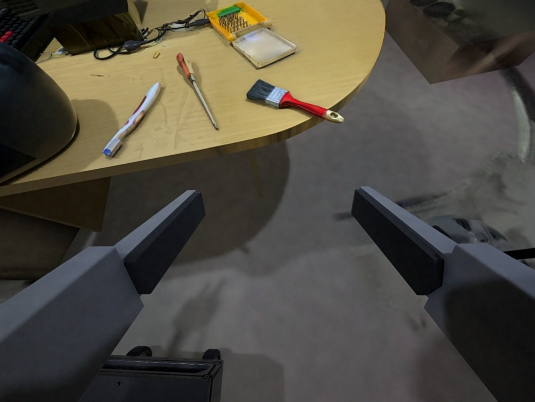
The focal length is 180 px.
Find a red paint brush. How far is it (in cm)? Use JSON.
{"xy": [272, 97], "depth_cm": 33.3}
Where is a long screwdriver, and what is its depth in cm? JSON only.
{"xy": [190, 75], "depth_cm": 36.9}
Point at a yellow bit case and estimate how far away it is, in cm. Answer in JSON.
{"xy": [228, 24], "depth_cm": 46.0}
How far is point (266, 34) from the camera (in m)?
0.437
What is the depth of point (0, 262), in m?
0.805
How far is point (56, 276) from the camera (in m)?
0.034
